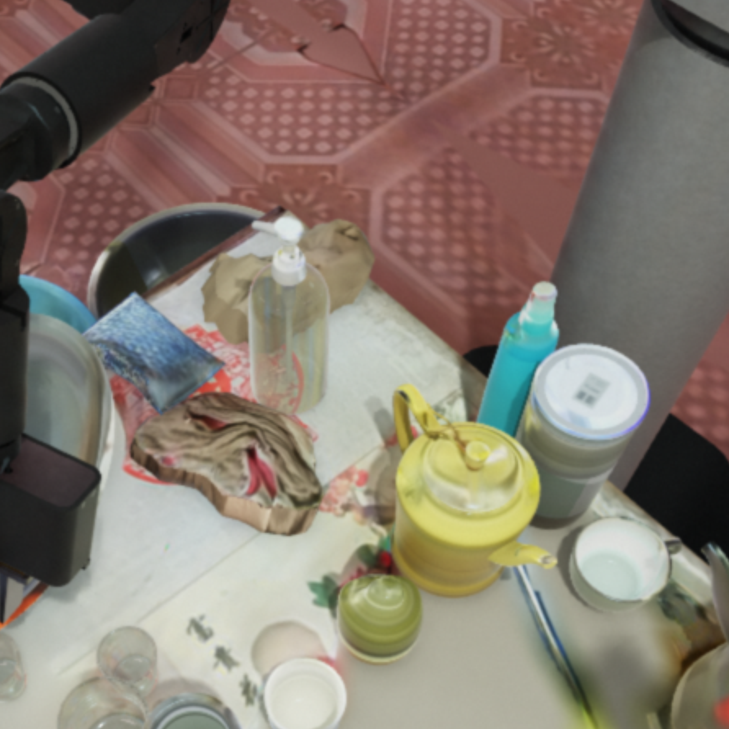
Tip to tip, the crumpled brown towel measures about 0.19 metres.
